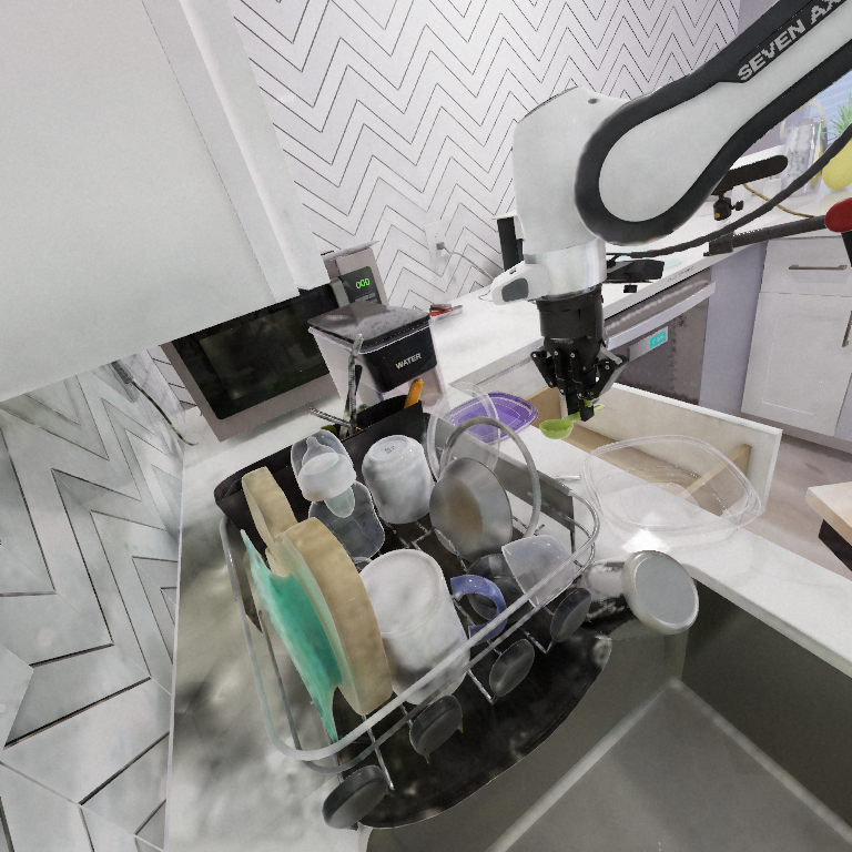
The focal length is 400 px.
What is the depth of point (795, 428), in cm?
176.9
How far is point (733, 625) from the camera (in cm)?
42.2
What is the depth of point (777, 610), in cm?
37.6
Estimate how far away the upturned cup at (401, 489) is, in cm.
51.4
